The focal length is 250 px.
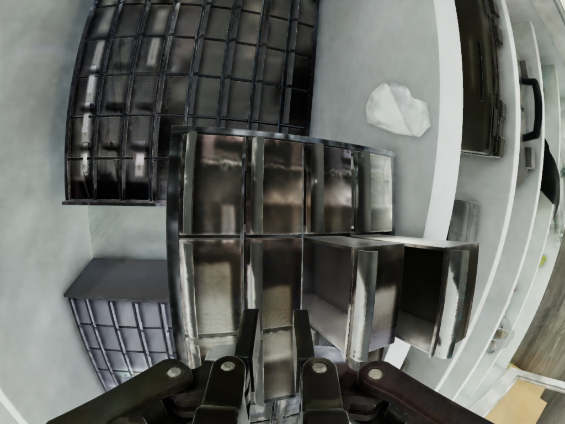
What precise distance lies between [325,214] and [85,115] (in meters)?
0.356

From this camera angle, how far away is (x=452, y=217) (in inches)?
14.07

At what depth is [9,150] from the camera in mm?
169

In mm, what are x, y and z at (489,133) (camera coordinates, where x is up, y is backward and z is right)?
(111, -262, 294)

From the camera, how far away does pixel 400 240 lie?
0.166 m

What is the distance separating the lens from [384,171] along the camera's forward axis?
8.21 inches

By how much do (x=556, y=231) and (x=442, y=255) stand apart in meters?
0.973

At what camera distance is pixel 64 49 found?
237 millimetres

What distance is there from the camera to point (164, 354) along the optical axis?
15.64 inches

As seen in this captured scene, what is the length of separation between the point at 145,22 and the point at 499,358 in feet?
5.234

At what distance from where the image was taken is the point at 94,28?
23.5cm

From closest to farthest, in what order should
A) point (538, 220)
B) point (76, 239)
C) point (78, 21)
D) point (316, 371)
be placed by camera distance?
1. point (316, 371)
2. point (78, 21)
3. point (76, 239)
4. point (538, 220)

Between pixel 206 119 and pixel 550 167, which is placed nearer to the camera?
pixel 206 119

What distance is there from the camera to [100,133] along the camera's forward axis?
0.284m

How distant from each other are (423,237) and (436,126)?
91 millimetres

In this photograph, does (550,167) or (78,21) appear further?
(550,167)

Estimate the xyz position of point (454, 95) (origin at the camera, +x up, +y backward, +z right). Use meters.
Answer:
(0.100, -0.166, 0.148)
